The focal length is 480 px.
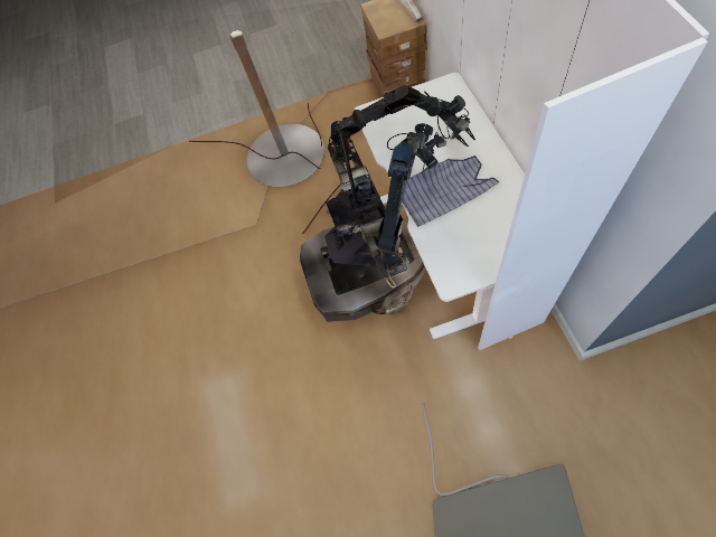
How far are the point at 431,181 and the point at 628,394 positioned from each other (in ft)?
4.82

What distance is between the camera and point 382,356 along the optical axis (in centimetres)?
270.1

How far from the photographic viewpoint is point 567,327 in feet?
8.40

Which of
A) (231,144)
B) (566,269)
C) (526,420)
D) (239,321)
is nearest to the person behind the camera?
(566,269)

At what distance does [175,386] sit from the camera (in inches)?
109.78

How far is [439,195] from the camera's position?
7.277 feet

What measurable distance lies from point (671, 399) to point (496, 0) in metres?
2.04

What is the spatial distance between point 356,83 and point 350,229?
6.136 ft

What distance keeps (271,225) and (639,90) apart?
2422 mm

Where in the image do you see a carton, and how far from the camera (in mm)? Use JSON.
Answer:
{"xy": [396, 17], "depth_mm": 3027}

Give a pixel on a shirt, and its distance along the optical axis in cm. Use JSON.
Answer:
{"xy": [459, 176], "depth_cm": 225.3}

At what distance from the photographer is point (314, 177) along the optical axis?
3334 mm

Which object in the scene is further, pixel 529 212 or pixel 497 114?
pixel 497 114

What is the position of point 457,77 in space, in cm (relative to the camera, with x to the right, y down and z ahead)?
(52.0, -100.1, 254.2)

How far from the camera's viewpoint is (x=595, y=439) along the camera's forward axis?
2367 millimetres

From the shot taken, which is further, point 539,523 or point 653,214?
point 539,523

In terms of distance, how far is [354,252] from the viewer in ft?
8.16

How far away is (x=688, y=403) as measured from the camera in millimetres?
2382

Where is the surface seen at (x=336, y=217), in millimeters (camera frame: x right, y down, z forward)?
(-103, -239, 2277)
